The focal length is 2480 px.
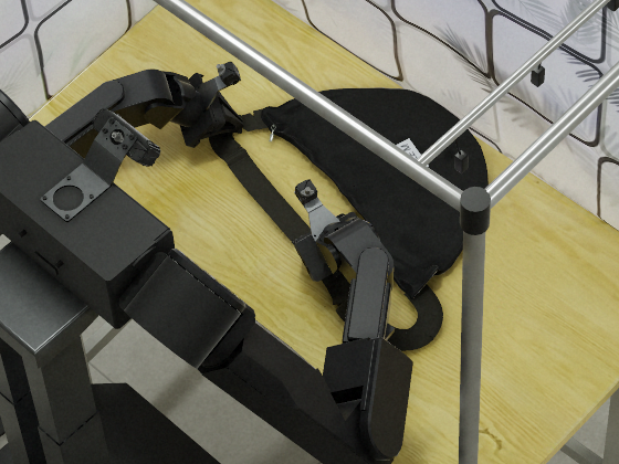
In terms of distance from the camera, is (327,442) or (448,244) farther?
(448,244)

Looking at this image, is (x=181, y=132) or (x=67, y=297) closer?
(x=67, y=297)

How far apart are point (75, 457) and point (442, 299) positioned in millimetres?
598

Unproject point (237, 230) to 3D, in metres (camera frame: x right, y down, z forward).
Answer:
(-0.109, -0.003, 3.739)

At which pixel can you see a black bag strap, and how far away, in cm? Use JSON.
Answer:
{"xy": [240, 168], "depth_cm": 379.6}

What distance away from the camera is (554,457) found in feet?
14.230

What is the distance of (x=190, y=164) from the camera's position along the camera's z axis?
381.0 cm

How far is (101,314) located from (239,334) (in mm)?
188

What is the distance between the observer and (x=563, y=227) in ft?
12.200

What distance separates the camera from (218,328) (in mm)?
3112

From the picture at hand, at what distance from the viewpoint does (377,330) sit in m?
3.414

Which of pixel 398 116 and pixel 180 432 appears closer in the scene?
pixel 398 116

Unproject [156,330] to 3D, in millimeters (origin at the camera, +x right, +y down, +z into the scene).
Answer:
(-191, 123, 3085)

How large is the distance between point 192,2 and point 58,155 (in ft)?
2.727

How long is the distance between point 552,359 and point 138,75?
29.45 inches

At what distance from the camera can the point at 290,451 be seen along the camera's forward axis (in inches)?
171.87

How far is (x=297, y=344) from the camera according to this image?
3623mm

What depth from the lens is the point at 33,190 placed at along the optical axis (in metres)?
3.184
